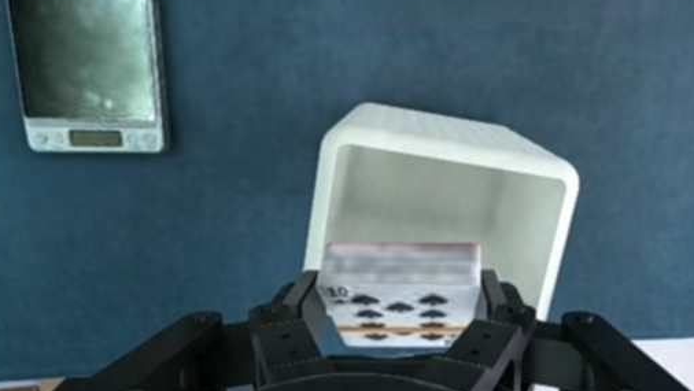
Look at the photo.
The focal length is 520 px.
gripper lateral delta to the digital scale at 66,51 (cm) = left by 26
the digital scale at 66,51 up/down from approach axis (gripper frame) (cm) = up by 11
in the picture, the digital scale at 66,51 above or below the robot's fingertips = above
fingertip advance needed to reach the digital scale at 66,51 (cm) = 22
